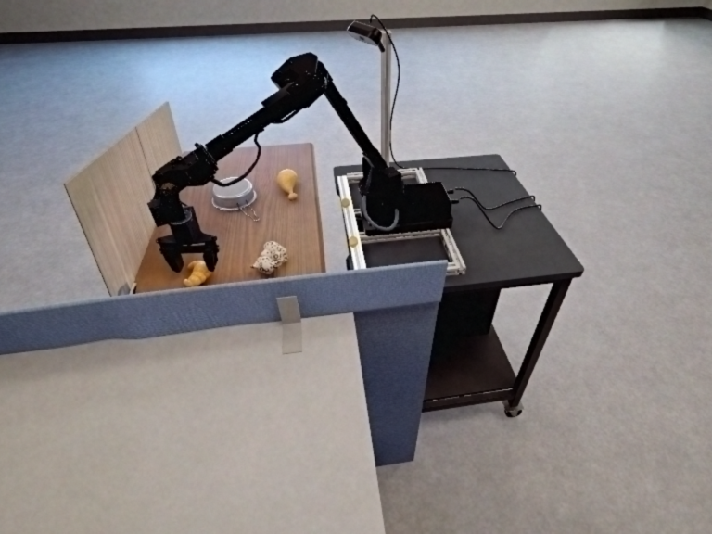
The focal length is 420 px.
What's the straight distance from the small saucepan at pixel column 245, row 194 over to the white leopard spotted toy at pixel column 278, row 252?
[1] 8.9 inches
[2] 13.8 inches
1
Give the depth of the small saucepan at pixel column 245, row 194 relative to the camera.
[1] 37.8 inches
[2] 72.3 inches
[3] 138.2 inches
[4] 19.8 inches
1
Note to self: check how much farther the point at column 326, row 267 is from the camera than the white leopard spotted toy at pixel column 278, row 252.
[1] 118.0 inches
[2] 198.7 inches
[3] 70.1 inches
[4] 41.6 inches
4
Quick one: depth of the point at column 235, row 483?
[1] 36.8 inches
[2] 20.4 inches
2
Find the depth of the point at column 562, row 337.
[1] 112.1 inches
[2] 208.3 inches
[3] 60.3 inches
3
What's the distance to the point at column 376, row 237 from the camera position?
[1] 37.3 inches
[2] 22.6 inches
1
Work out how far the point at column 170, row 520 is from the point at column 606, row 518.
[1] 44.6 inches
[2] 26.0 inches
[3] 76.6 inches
1
